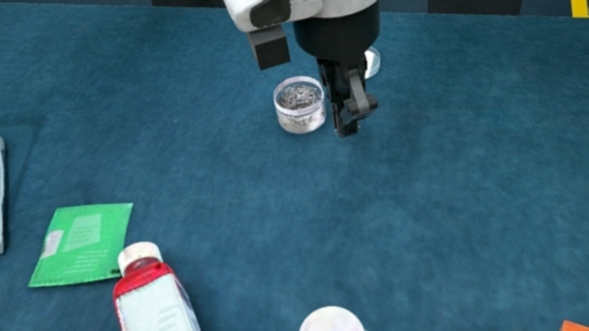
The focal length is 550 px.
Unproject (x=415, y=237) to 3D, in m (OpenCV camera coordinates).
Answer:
(0.120, 0.072, 0.543)

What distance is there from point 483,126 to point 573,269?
7.42 inches

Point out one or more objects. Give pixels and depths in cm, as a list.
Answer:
- clear paper clip jar (295, 122): 63.6 cm
- green flat sachet (82, 234): 59.6 cm

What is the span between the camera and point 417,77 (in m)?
0.683

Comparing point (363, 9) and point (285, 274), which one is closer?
point (363, 9)

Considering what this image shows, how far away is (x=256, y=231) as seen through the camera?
0.574 meters

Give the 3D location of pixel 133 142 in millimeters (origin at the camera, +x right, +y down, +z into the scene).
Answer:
(-200, -29, 683)

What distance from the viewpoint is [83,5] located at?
897mm

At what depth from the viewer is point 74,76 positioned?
78.3cm

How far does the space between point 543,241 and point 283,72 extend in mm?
378

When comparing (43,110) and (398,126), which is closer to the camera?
(398,126)

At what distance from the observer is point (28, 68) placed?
0.810m

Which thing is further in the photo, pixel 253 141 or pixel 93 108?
pixel 93 108

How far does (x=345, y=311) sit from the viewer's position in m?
0.264

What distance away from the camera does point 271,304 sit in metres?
0.520

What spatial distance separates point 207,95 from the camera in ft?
2.356

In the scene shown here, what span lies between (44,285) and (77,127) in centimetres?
23.1

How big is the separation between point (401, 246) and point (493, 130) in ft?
0.604
